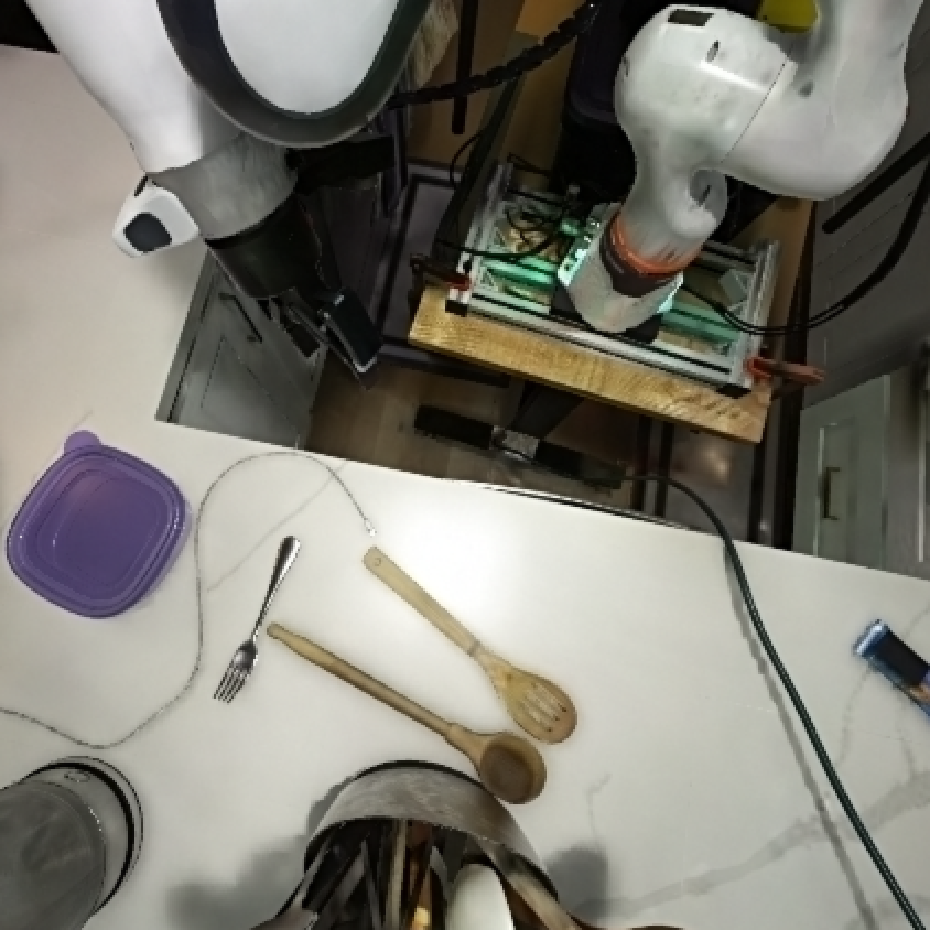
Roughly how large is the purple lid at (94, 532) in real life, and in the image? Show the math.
Real size: about 17.2 cm
Edges: (49, 601), (143, 460)
Size in pixels = sqrt((143 - 49)^2 + (601 - 460)^2) = 169 px
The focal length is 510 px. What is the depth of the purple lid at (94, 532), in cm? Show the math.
Depth = focal length * real size / size in pixels = 510 * 17.2 / 169 = 51.9 cm
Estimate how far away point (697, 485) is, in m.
1.539
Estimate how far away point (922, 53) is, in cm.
129.8
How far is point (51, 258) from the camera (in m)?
0.675
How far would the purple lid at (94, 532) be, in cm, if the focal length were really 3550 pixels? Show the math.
Depth = focal length * real size / size in pixels = 3550 * 17.2 / 169 = 361.3 cm
